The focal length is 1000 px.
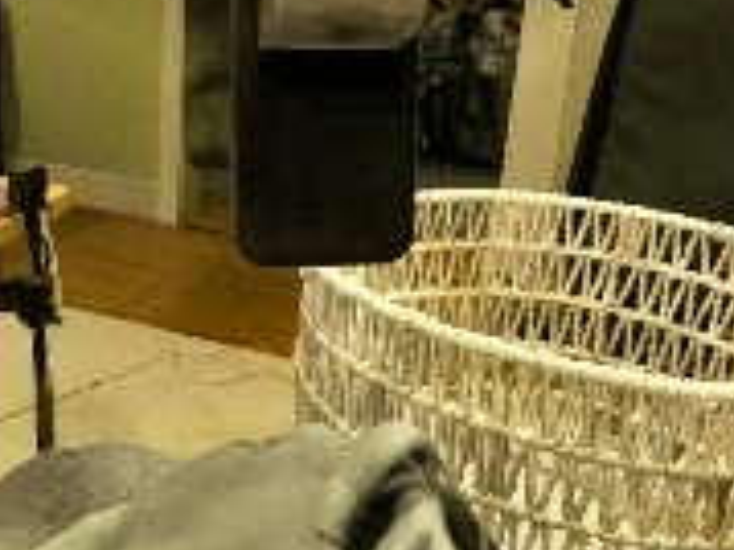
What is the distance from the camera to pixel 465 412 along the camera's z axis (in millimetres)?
762

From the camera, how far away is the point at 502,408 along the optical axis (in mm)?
750

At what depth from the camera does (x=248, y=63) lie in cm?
11.4

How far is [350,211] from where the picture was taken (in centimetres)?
12.1

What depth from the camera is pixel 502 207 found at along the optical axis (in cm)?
119.3

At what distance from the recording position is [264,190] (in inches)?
4.64

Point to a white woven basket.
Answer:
(342, 375)
